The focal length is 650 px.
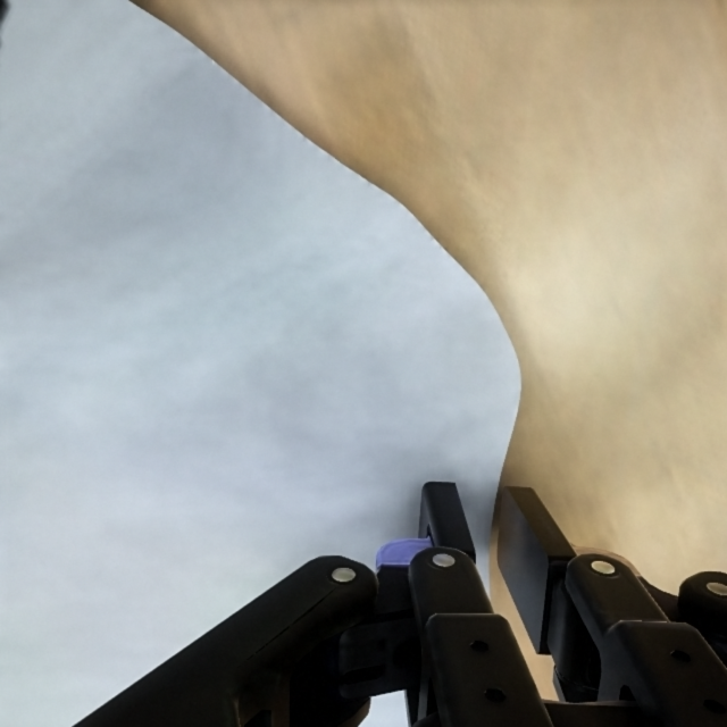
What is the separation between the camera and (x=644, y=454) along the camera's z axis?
164 mm

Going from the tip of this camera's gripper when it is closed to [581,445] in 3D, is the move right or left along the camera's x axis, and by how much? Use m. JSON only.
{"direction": "right", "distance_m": 0.027}

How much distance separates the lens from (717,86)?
14.4cm

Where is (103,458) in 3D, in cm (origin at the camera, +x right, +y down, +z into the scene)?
(-6.5, 2.4, 16.1)

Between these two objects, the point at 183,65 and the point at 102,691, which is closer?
the point at 183,65

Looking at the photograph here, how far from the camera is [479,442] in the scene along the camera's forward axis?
0.159 metres

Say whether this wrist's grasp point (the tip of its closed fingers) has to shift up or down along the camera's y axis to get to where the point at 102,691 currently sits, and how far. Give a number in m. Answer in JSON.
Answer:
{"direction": "down", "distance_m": 0.050}

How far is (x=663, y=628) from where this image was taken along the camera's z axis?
0.092 meters

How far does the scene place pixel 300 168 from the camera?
144mm

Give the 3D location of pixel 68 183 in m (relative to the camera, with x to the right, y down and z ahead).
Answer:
(-0.066, -0.040, 0.144)

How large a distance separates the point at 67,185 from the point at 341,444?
86 mm

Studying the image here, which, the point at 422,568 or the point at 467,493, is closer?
the point at 422,568

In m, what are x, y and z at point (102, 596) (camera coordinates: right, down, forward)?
(-0.068, 0.061, 0.169)

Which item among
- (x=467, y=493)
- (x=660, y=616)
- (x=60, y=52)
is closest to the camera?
(x=660, y=616)

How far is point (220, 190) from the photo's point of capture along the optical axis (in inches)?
5.72

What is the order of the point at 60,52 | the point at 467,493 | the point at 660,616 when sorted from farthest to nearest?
the point at 467,493, the point at 60,52, the point at 660,616

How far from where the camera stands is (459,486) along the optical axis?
16.2 centimetres

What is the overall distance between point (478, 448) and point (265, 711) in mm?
85

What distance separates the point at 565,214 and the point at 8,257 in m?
0.129

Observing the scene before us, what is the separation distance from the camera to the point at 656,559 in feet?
0.562

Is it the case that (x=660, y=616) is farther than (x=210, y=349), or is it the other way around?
(x=210, y=349)

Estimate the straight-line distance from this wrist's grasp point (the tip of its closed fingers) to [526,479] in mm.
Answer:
17

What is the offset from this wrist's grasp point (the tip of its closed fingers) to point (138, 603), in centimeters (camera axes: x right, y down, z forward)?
(-8.7, 2.4, 0.7)

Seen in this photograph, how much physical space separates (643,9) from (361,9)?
0.061 metres

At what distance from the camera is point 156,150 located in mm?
142

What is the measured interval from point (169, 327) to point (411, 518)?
0.249 feet

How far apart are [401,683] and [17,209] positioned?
0.128 meters
